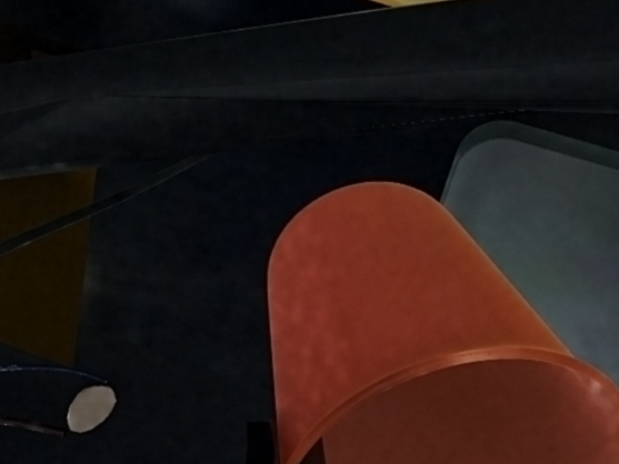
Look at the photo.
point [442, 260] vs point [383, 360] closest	point [383, 360]
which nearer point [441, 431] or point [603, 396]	point [603, 396]
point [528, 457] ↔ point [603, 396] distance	4.3 centimetres
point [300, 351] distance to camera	19.0 centimetres
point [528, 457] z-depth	21.4 centimetres
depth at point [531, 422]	21.6 centimetres
